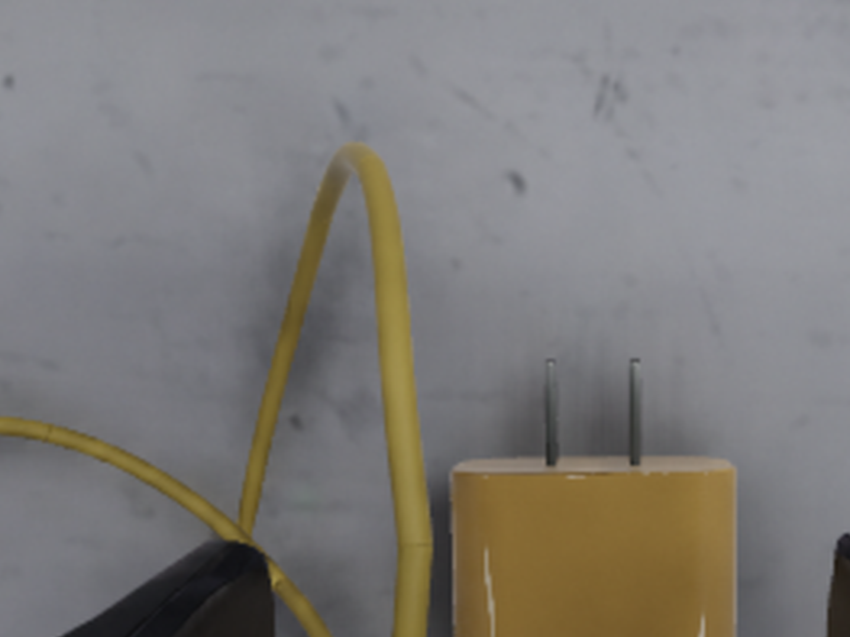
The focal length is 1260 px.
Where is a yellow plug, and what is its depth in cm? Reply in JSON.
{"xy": [563, 567], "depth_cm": 18.1}
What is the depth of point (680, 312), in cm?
20.4
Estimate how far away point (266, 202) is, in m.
0.201
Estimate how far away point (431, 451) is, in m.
0.206
